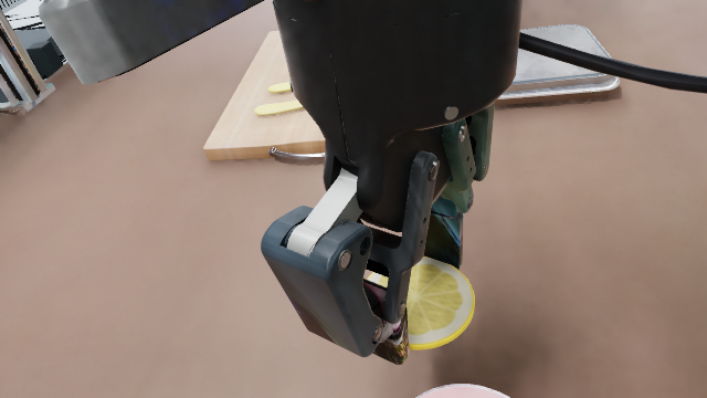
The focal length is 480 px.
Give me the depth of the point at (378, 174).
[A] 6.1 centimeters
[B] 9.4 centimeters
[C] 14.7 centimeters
C

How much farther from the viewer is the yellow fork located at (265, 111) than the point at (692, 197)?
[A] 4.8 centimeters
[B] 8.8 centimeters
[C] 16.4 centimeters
C

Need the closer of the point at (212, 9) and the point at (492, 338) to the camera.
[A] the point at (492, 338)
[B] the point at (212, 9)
B

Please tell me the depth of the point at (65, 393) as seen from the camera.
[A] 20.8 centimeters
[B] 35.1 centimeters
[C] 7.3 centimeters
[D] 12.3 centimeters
B

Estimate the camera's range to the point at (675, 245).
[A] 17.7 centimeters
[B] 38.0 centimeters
B

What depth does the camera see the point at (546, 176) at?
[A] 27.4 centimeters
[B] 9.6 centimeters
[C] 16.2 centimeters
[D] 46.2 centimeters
D

